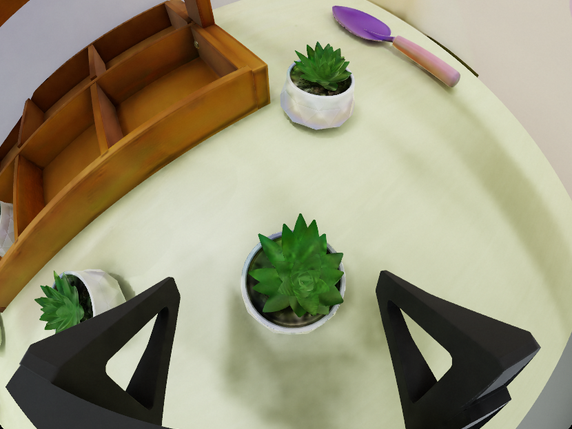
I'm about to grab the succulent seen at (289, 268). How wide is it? Approximately 56 mm.
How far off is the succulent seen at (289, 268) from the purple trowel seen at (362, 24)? Approximately 352 mm.
